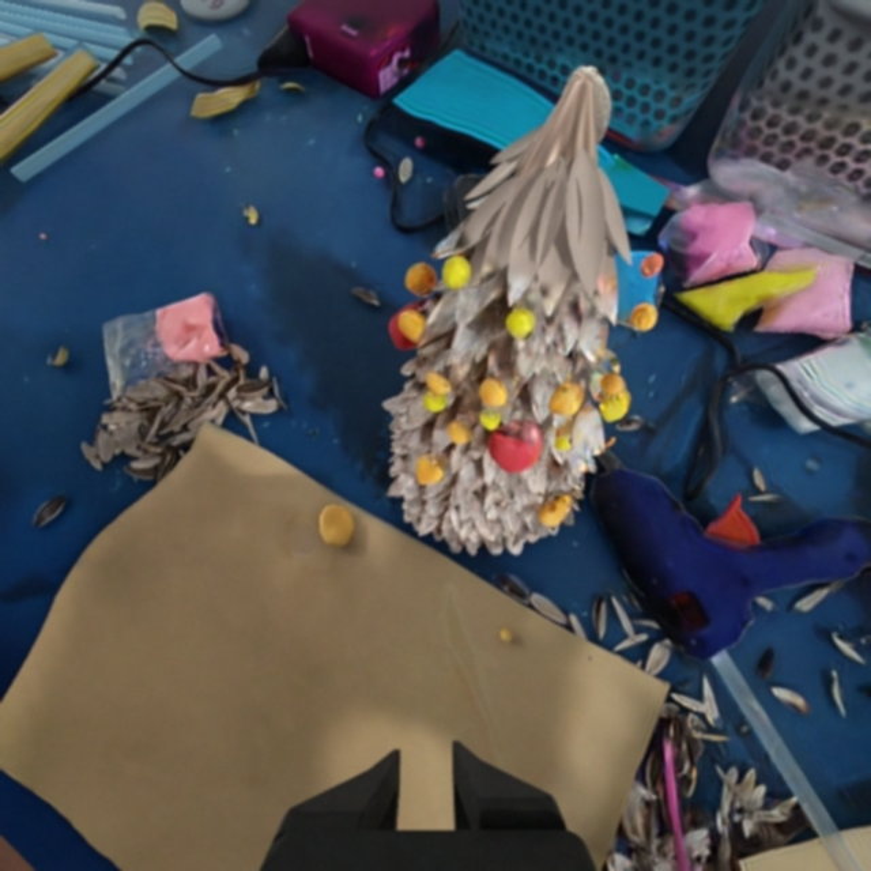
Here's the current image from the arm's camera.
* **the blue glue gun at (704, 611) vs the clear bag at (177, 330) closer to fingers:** blue glue gun
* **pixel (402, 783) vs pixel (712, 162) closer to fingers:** pixel (402, 783)
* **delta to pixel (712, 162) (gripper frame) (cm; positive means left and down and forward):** -20.7, -34.6, 8.6
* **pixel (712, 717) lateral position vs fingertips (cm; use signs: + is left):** -14.7
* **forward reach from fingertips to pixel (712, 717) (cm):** 4.8
